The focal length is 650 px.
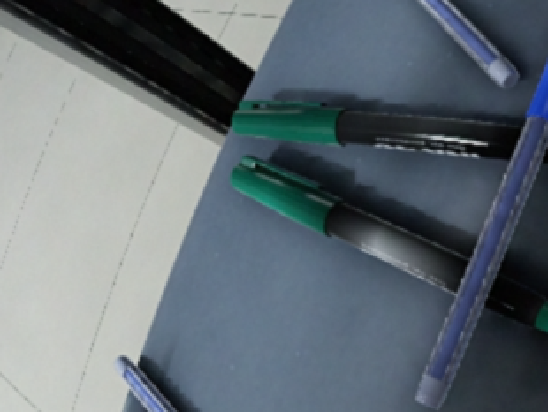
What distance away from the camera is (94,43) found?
688 millimetres

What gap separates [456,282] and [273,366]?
0.265 ft

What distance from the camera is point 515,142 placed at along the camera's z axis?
0.195m

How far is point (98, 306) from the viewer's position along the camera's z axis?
1672 mm

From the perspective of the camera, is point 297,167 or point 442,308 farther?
point 297,167

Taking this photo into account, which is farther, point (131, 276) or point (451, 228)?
point (131, 276)

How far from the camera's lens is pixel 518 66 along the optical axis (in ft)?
0.706

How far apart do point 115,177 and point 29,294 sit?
46.7 cm

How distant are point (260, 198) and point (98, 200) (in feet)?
5.333

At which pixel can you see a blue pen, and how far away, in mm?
[534, 151], 183 mm

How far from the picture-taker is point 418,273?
0.202 m

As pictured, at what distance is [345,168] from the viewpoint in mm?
244

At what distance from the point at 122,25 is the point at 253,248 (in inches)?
20.85

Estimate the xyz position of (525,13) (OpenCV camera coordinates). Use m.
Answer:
(0.089, -0.074, 0.220)

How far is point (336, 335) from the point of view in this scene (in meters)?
0.224

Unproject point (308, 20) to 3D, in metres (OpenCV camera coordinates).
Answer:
(0.013, -0.082, 0.280)

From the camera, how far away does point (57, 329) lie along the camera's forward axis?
1.756 meters
